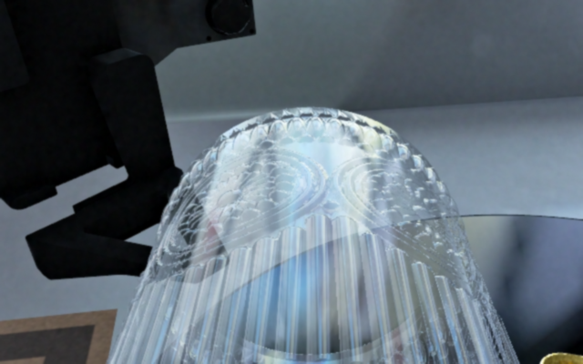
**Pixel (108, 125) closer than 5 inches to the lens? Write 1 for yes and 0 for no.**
0

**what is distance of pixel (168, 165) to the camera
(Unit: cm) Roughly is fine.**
Around 25 centimeters

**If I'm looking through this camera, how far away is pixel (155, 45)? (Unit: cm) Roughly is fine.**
Around 26 centimeters

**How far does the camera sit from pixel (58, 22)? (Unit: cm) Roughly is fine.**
Around 22 centimeters

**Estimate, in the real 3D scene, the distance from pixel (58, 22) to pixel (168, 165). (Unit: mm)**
Around 71 millimeters

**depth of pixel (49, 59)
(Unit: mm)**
Around 221 millimeters

